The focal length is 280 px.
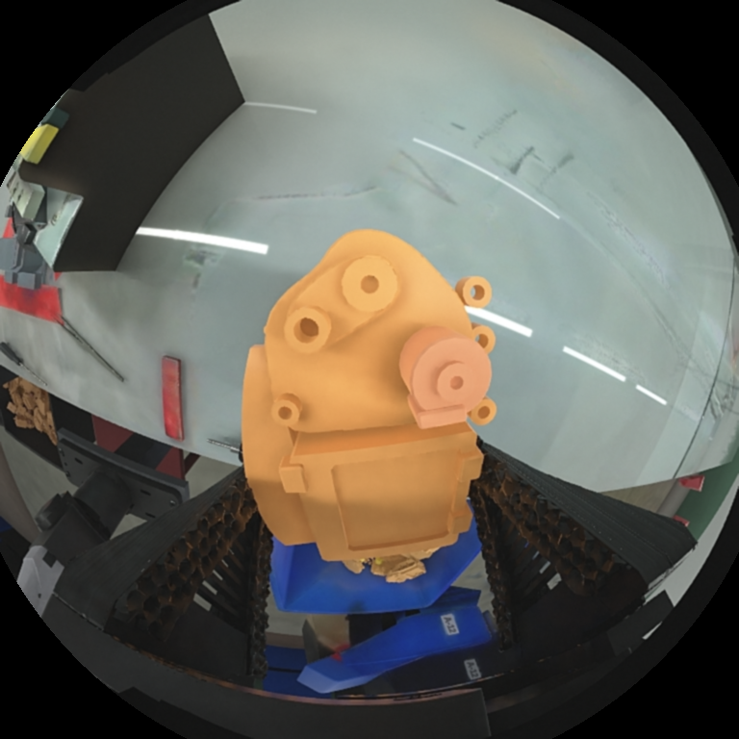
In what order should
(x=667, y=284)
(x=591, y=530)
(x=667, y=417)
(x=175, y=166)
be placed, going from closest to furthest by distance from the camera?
(x=591, y=530) < (x=175, y=166) < (x=667, y=284) < (x=667, y=417)

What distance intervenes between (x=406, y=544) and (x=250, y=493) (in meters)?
0.051

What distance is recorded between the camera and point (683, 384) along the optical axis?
357 millimetres

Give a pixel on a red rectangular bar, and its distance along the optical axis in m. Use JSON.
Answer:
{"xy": [173, 416], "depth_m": 0.216}

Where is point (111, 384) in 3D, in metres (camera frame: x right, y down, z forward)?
(-0.259, 0.015, 0.201)

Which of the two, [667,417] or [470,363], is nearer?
[470,363]

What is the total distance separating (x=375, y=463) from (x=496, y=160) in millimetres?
274

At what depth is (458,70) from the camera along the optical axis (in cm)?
15.7

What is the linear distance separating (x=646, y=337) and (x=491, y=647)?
53.78 inches

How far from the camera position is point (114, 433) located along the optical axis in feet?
1.660

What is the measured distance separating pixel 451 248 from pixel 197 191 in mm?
218

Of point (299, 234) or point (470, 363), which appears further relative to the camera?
point (299, 234)

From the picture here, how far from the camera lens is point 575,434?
1.009ft

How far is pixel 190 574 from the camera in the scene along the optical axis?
0.037 metres

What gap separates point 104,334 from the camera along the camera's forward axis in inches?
7.34

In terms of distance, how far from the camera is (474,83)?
16.3 cm

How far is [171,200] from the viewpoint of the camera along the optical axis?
0.166 m

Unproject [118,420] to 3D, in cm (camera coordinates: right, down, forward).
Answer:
(-26.4, 5.4, 21.3)
